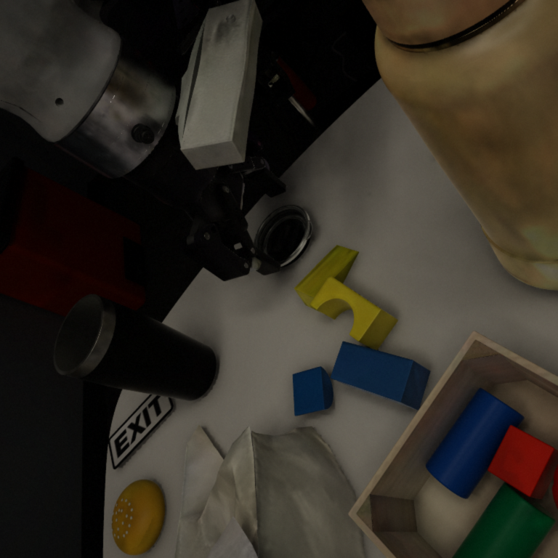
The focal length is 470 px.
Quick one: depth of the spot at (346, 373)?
344 mm
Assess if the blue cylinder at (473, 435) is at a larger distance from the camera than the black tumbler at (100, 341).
no
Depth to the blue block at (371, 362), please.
334 mm
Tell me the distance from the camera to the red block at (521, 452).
255 mm
